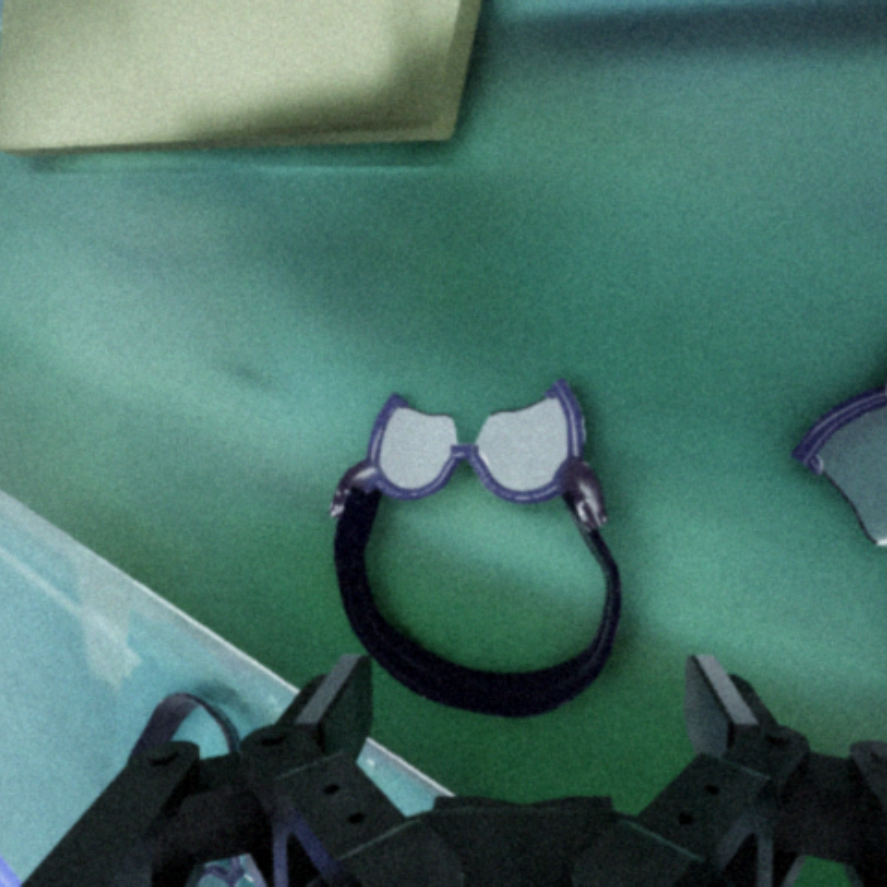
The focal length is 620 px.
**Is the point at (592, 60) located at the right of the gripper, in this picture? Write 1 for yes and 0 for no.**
1

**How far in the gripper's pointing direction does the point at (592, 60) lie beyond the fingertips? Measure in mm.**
about 124 mm

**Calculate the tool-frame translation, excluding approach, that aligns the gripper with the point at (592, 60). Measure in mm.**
27 mm to the right, 226 mm up

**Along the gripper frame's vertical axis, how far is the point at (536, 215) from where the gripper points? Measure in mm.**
162 mm up

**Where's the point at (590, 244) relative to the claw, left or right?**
right

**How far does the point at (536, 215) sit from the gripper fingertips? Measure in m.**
about 0.21 m

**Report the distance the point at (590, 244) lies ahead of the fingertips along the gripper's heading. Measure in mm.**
about 120 mm

